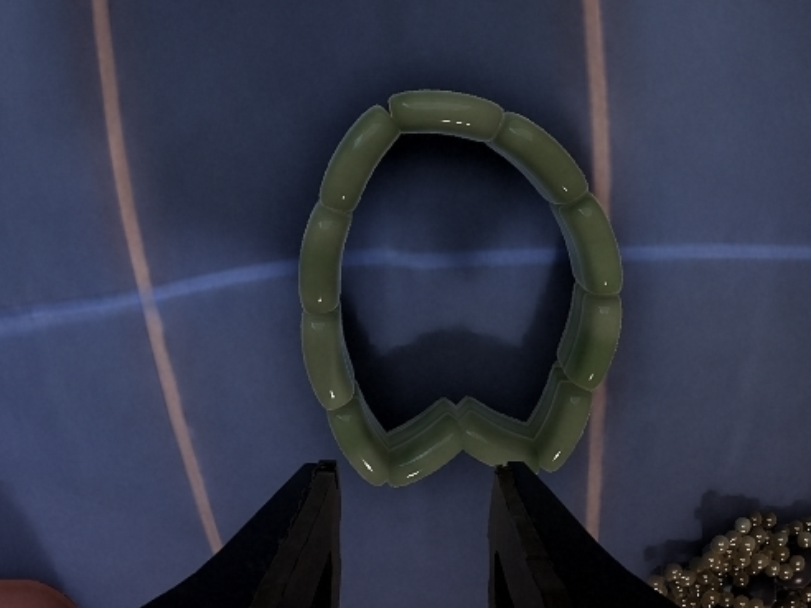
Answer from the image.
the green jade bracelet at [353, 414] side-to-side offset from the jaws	0.011 meters left
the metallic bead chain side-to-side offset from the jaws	0.071 meters right
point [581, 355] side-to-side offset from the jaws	0.029 meters right
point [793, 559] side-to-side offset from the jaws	0.097 meters right
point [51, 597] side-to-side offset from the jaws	0.104 meters left
